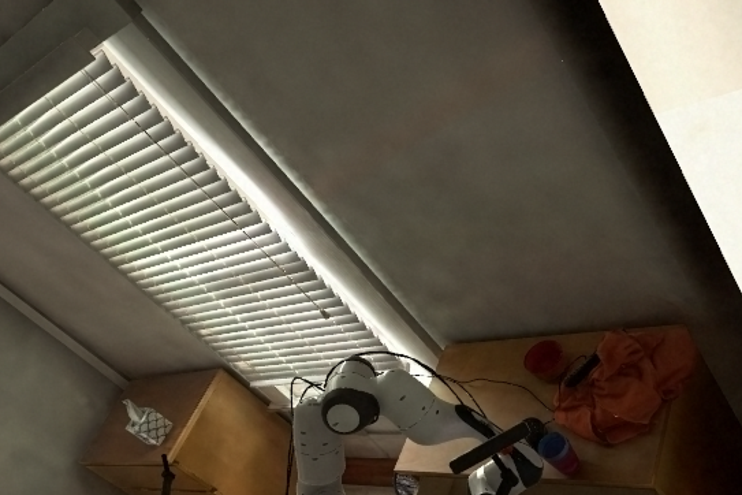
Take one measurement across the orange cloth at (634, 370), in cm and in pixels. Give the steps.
True size ≈ 36.5 cm
Edges: (575, 434), (672, 329)
Size in the image = √((672 - 575)² + (434 - 329)²) = 143 px
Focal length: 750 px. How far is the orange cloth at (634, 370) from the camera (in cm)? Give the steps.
Depth = focal length · true size / size in the image = 750 · 36.5 / 143 = 191.4 cm
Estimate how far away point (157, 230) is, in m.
2.444
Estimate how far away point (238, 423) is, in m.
3.372
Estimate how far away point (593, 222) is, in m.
1.828
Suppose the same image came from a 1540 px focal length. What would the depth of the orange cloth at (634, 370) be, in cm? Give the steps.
Depth = focal length · true size / size in the image = 1540 · 36.5 / 143 = 393.1 cm
